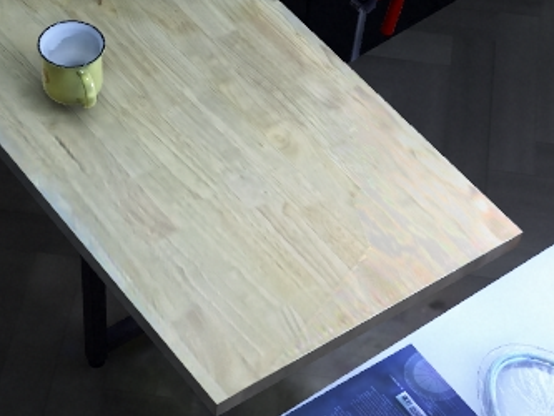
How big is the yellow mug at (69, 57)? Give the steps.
Physical span ~ 12.2 cm
Edge pixels: (67, 104), (72, 19)
Span in the image = sqrt((72 - 67)**2 + (104 - 19)**2) = 85 px
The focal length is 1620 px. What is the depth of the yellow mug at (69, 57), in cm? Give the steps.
Depth = focal length * physical span / span in the image = 1620 * 12.2 / 85 = 232.5 cm
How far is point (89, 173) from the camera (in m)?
2.26
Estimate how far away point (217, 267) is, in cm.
215.8
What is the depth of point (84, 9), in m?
2.47
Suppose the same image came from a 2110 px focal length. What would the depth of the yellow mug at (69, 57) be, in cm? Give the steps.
Depth = focal length * physical span / span in the image = 2110 * 12.2 / 85 = 302.8 cm
